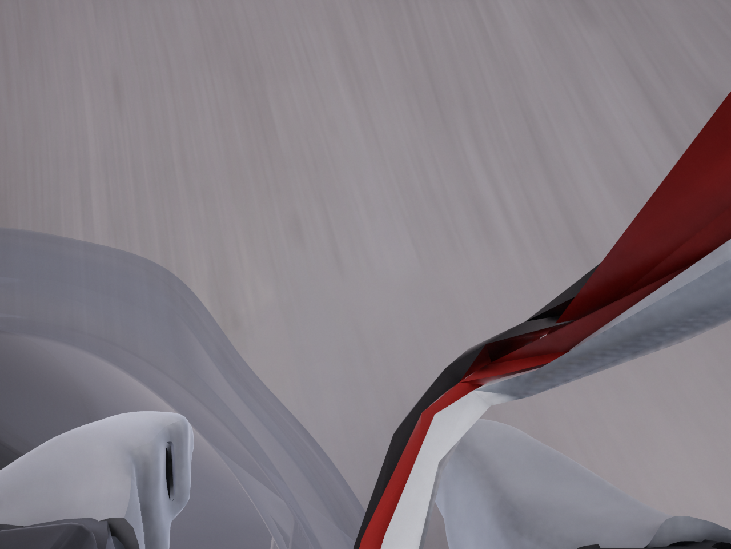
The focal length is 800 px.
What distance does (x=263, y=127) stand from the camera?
389mm

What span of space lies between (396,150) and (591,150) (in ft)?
0.277

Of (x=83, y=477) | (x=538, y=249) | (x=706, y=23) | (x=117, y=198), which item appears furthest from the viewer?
(x=117, y=198)

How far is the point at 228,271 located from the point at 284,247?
0.027m

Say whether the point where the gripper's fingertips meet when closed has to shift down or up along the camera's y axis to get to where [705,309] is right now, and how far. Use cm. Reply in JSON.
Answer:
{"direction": "up", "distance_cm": 2.0}

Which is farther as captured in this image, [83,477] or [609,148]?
[609,148]

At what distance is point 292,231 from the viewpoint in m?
0.354

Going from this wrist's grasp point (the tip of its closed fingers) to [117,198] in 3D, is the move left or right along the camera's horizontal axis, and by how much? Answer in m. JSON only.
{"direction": "left", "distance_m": 0.121}

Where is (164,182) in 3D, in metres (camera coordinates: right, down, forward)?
(-0.099, -0.045, 0.393)

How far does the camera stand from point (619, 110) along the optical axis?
0.330 meters

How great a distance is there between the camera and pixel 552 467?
7.6cm

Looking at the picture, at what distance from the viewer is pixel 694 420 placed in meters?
0.266

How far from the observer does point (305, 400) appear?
0.315 m

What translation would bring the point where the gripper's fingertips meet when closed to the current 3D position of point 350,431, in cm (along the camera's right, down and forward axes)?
(-0.2, 3.8, 20.1)

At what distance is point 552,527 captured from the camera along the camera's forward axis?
6.3 cm

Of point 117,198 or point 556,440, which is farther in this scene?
point 117,198

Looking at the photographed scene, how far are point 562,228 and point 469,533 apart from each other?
0.249 m

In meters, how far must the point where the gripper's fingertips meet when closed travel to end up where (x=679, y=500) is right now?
0.193

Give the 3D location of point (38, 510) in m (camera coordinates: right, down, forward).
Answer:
(-0.027, 0.020, 0.067)

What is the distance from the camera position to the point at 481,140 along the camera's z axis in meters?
0.345

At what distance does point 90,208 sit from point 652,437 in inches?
11.17

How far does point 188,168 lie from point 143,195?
1.03 inches

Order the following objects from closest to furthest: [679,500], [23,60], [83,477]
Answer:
[83,477]
[679,500]
[23,60]

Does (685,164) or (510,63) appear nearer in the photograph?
(685,164)

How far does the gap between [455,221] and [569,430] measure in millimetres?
99

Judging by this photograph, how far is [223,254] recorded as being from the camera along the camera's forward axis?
14.22 inches

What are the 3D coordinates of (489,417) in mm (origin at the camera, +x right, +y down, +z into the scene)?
(45, 52, 289)
